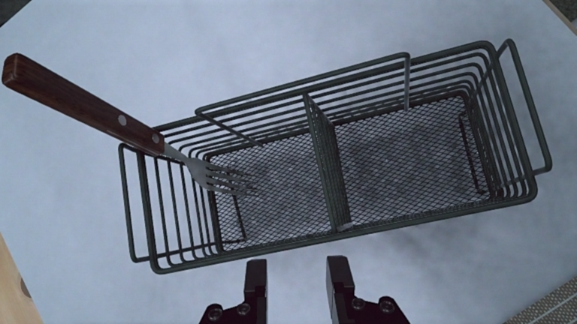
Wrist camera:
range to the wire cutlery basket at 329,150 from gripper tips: 11.4 cm
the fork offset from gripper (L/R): Left 10.0 cm
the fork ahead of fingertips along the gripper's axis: 5.8 cm
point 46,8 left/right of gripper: Left
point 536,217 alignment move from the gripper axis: Right 18.1 cm; down 5.9 cm
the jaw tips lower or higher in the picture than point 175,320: Higher
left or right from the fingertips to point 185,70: Left
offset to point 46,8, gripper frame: Left 24.0 cm; up 5.2 cm; forward 33.9 cm
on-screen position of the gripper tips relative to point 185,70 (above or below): Below
